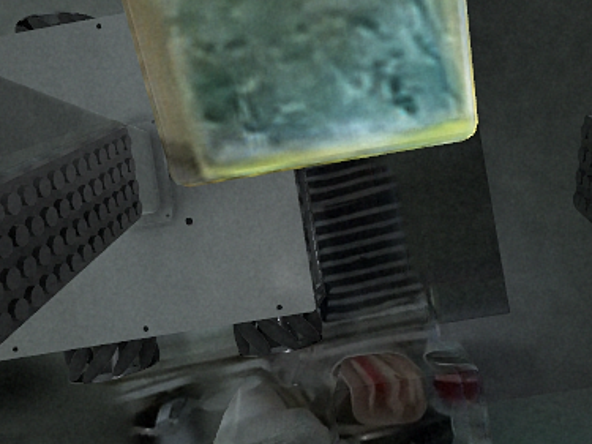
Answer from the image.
I need to know which of the surface at column 33, row 215 and the surface at column 87, row 128 is farther from the camera. Return JSON. Answer: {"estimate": "surface at column 87, row 128"}
I need to know which of the surface at column 14, row 180 and the surface at column 385, row 7 is farther from the camera. Return JSON. Answer: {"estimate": "surface at column 385, row 7"}
I need to know which of the surface at column 278, row 236 and the surface at column 308, row 3 is farther from the camera. Return JSON. Answer: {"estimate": "surface at column 278, row 236"}
Camera-to-surface at column 303, row 199 range? Answer in mm. Return JSON. Answer: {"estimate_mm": 1051}
